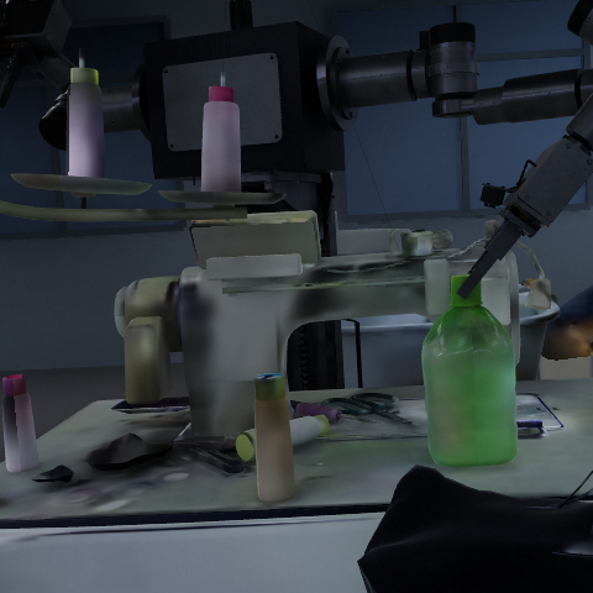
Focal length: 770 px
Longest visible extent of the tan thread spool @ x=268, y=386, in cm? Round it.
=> 13
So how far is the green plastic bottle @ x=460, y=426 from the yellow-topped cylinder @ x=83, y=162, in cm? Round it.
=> 47
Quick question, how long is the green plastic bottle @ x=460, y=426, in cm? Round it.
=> 17
